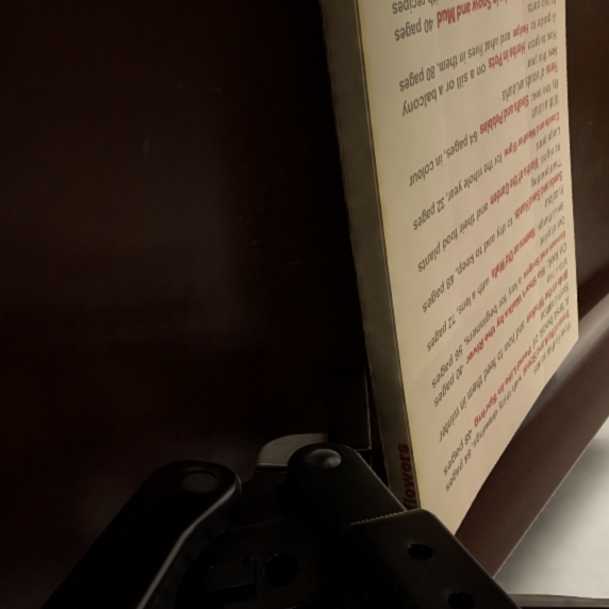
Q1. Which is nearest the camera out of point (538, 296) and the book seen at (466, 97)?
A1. the book seen at (466, 97)

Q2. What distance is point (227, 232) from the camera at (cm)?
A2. 13.9 cm

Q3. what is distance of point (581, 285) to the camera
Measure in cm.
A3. 33.7 cm

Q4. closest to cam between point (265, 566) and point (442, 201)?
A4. point (265, 566)

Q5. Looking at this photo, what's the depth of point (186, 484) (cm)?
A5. 11.3 cm

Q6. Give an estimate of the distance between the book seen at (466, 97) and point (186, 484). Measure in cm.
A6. 10.9 cm

